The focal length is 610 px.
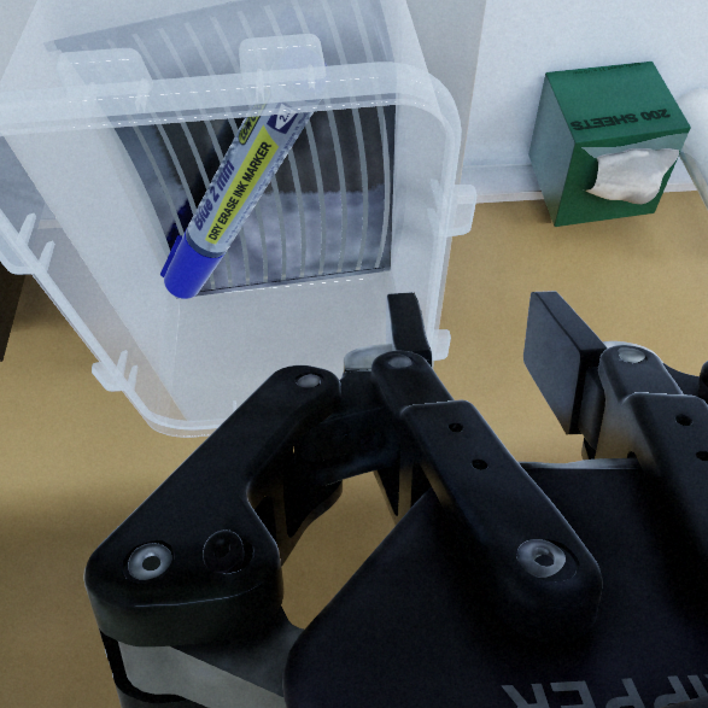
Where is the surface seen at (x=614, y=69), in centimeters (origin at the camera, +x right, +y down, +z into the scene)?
(27.9, -30.5, 65.0)

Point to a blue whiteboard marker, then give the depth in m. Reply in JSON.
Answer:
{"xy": [249, 158], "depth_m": 0.213}

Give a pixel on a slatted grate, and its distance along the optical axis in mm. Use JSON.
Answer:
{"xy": [352, 204], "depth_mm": 261}

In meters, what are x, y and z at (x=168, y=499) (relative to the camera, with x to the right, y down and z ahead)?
(-0.026, 0.020, 0.086)

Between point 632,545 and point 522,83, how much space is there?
682 millimetres

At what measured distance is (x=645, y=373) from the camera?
11.6 centimetres

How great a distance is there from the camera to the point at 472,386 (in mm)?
616

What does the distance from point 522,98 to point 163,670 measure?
28.25 inches

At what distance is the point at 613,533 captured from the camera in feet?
0.274

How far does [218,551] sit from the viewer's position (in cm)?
7.8

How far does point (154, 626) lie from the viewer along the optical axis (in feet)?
0.240

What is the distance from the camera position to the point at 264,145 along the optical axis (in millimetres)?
208

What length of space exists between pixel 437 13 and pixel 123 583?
19.4 centimetres

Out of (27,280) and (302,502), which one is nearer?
(302,502)

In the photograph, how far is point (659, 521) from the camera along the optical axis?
8.5 cm

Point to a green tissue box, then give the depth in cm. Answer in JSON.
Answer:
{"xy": [590, 115], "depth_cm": 61.5}

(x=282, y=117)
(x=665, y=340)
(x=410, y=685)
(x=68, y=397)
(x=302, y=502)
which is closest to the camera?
(x=410, y=685)

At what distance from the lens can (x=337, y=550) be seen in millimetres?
530

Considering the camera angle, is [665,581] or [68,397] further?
[68,397]
